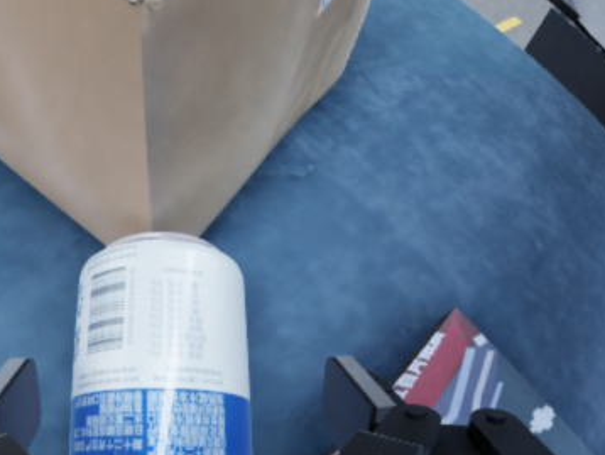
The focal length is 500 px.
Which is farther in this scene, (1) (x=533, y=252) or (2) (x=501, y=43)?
(2) (x=501, y=43)

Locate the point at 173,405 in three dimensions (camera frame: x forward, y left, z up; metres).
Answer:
(0.136, 0.037, -0.052)

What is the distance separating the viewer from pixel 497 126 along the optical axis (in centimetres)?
33.9

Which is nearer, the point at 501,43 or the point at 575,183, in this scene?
the point at 575,183

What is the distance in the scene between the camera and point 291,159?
0.276 m

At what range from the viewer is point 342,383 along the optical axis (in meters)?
0.130

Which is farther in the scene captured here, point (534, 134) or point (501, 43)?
point (501, 43)

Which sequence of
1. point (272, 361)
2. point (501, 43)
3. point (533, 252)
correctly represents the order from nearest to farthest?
1. point (272, 361)
2. point (533, 252)
3. point (501, 43)

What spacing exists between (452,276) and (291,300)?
3.62 inches

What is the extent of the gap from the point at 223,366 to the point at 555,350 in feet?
0.662

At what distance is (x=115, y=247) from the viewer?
0.528ft

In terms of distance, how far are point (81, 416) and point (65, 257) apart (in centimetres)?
10.1

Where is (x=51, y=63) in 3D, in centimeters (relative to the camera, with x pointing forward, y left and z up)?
(11.8, 6.6, 4.6)

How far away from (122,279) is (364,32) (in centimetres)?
28.1

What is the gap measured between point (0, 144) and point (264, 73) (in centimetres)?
13.2

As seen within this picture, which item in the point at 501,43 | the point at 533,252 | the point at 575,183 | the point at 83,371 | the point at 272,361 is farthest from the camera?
the point at 501,43

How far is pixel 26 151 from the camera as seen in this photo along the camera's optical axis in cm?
19.4

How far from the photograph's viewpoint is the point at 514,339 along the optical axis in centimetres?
25.4

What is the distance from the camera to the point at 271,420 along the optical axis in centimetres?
20.3

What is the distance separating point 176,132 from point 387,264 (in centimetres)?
14.7

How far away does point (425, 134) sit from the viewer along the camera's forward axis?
1.029 feet

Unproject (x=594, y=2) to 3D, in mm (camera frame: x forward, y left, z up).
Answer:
(457, -330, 248)

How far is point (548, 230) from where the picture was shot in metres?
0.301
